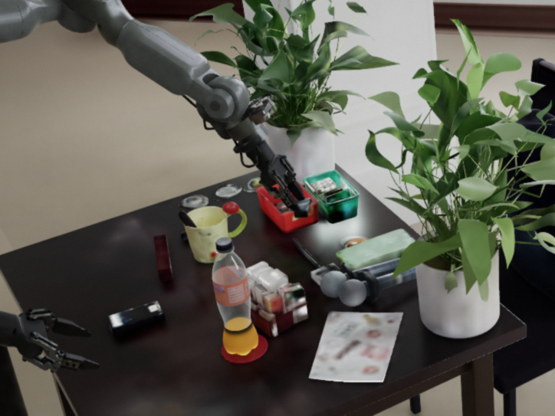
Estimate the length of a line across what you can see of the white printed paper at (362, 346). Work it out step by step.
True span ≈ 14.4 cm
Edges: (318, 344), (393, 348)
Span in pixels = √((393 - 318)² + (348 - 344)²) = 75 px
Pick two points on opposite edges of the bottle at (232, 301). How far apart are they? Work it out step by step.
True span ≈ 6.2 cm
Edges: (217, 304), (250, 298)
Span in pixels = √((250 - 217)² + (304 - 298)²) = 34 px
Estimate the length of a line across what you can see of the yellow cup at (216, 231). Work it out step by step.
True span ≈ 13.3 cm
Edges: (188, 240), (246, 223)
Span in pixels = √((246 - 188)² + (240 - 223)²) = 60 px
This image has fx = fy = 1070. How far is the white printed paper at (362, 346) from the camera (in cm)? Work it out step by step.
Depth = focal length · true span / span in pixels = 1070 · 14.4 / 75 = 205.4 cm
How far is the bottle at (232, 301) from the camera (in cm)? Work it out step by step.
Depth = focal length · true span / span in pixels = 1070 · 6.2 / 34 = 195.1 cm
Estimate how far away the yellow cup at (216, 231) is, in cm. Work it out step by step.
Depth = focal length · true span / span in pixels = 1070 · 13.3 / 60 = 237.2 cm
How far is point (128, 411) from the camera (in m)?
1.914
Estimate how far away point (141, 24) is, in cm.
219.2
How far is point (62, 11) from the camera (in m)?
2.174
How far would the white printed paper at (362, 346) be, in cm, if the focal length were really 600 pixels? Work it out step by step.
Depth = focal length · true span / span in pixels = 600 · 14.4 / 75 = 115.2 cm
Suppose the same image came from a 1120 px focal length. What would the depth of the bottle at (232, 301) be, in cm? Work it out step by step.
Depth = focal length · true span / span in pixels = 1120 · 6.2 / 34 = 204.2 cm
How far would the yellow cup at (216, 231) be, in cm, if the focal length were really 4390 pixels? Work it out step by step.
Depth = focal length · true span / span in pixels = 4390 · 13.3 / 60 = 973.1 cm
